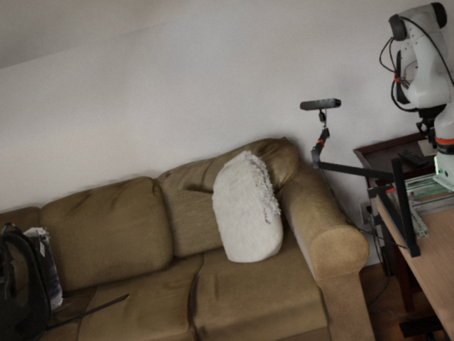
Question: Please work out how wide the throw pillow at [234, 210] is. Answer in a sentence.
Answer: The width of the throw pillow at [234, 210] is about 0.9 feet.

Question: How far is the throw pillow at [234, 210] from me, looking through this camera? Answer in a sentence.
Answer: The camera sees the throw pillow at [234, 210] at a depth of 9.5 feet.

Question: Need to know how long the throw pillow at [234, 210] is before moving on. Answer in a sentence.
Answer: The estimated length of the throw pillow at [234, 210] is 1.5 feet.

